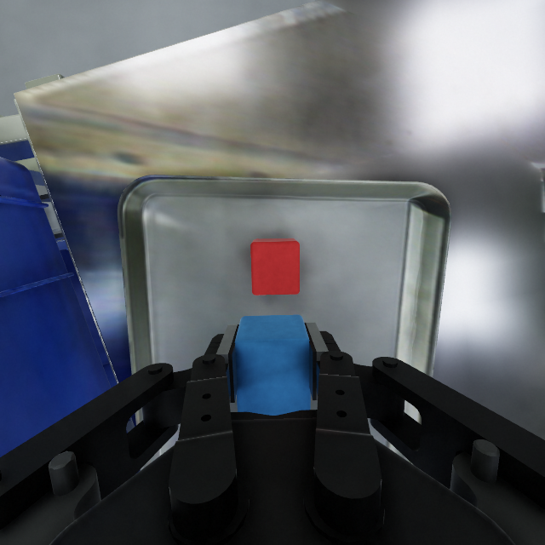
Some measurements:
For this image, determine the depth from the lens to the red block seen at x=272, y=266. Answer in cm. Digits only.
21
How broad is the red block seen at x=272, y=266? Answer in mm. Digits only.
35
